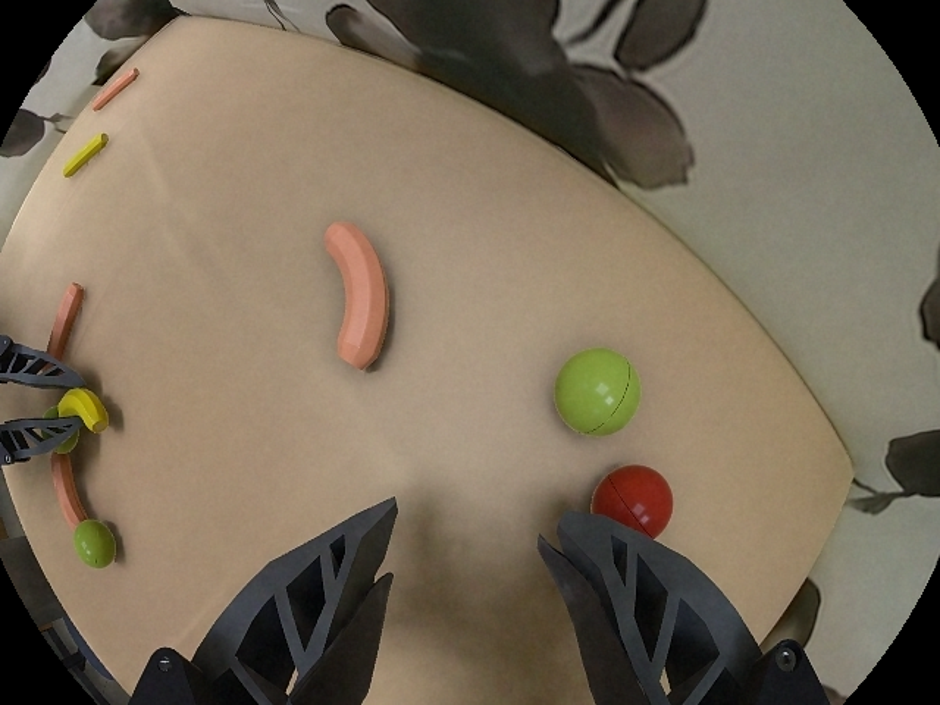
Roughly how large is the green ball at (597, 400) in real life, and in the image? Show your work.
Physical size ≈ 3.2 cm
Edges: (597, 348), (597, 436)
Size in the image = 436 - 348 = 88 px
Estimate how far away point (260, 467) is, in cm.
14.1
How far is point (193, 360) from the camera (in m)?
0.147
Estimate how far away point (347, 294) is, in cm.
13.8
